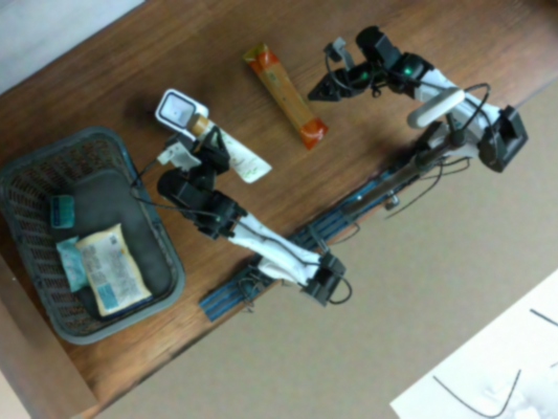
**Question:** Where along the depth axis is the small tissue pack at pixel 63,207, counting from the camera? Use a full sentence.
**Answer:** Along the camera's viewing axis, the small tissue pack at pixel 63,207 is 6.1 feet out.

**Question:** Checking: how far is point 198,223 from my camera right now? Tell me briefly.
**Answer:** Point 198,223 is at a depth of 4.8 feet.

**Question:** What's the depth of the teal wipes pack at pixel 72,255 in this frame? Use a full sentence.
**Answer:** The depth of the teal wipes pack at pixel 72,255 is 6.0 feet.

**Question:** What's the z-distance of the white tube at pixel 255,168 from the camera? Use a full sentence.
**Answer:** The distance from the camera to the white tube at pixel 255,168 comes out to 5.5 feet.

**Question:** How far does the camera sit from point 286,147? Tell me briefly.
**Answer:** The z-distance from the camera to point 286,147 is 6.5 feet.

